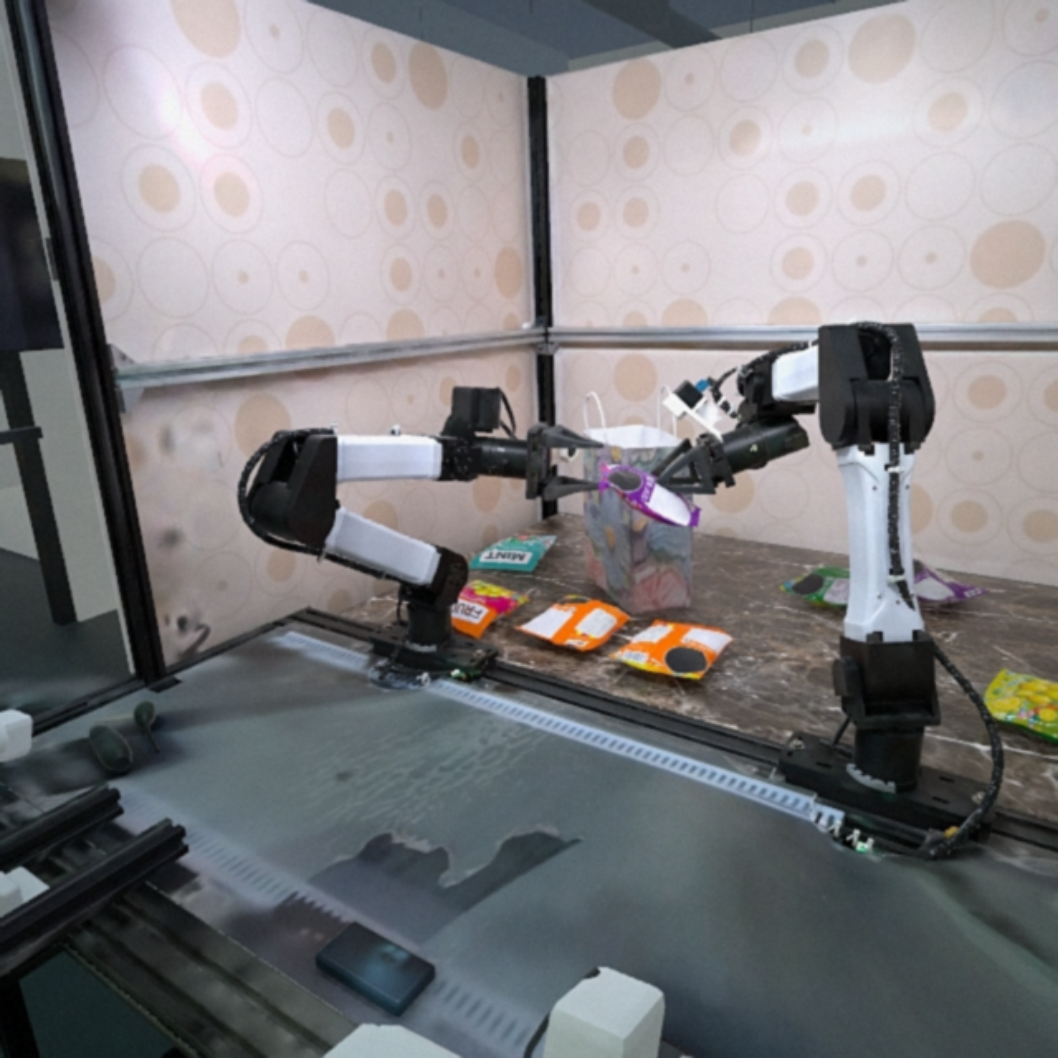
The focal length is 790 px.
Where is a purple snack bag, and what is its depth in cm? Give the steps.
Position in the image: (625, 480)
Edges: (603, 472), (698, 520)
Size in pixels = sqrt((698 - 603)**2 + (520 - 472)**2) = 106 px
Real size ~ 14.3 cm
Distance = focal length * real size / size in pixels = 790 * 14.3 / 106 = 106.6 cm
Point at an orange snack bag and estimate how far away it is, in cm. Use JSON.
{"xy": [693, 642], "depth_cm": 109.0}
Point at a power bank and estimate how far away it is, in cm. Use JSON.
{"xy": [349, 954], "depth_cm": 61.8}
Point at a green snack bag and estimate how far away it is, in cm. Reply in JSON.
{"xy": [815, 582], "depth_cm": 129.5}
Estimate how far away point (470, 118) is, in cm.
152.3
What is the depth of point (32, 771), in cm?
89.7
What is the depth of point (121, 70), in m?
0.981
